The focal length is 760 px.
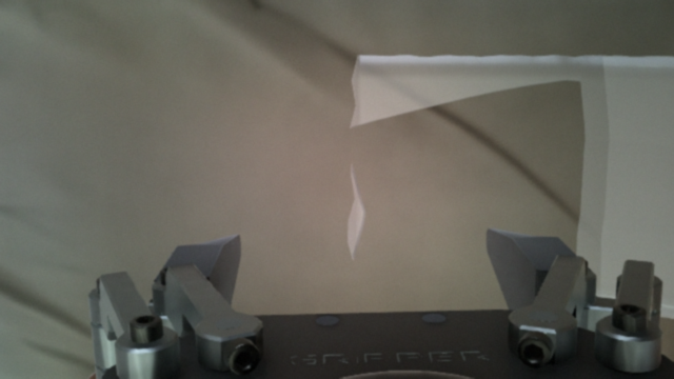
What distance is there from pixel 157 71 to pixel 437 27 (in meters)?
0.12

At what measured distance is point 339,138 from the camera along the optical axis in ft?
1.05

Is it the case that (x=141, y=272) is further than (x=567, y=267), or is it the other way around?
(x=141, y=272)

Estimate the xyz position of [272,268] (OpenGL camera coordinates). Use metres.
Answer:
(-0.029, -0.036, -0.341)

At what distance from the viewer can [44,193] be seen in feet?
1.17

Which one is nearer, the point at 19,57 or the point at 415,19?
the point at 415,19

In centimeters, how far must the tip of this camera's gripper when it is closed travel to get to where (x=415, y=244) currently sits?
9.1

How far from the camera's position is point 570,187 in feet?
1.00

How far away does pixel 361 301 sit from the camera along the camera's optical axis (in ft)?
1.10

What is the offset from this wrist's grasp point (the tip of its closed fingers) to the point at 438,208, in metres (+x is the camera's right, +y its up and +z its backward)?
(0.035, 0.007, -0.081)

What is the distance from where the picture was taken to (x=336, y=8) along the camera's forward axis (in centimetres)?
31.0

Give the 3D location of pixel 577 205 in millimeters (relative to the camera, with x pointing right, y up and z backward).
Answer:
(97, -7, -306)

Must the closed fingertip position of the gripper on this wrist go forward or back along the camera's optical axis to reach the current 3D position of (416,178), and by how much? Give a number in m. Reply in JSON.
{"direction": "forward", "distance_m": 0.081}

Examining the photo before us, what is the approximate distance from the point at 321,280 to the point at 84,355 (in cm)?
12.9

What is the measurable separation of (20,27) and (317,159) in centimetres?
14.8

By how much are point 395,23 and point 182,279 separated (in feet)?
0.61

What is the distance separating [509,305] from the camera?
202 mm

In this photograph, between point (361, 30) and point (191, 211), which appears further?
point (191, 211)

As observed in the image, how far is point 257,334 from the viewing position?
0.12 m

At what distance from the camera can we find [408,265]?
0.33m

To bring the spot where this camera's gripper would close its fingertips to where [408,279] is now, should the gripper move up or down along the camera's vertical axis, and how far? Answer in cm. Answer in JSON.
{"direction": "down", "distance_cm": 2.4}

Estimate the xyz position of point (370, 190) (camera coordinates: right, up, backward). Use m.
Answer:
(0.014, 0.000, -0.323)

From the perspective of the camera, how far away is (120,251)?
0.36 meters

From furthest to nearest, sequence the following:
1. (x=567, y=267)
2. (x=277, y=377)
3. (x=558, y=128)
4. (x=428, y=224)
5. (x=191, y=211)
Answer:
(x=191, y=211) → (x=428, y=224) → (x=558, y=128) → (x=567, y=267) → (x=277, y=377)

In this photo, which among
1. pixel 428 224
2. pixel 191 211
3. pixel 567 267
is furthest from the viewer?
pixel 191 211

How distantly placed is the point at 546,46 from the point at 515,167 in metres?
0.05

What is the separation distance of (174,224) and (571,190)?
0.17 metres
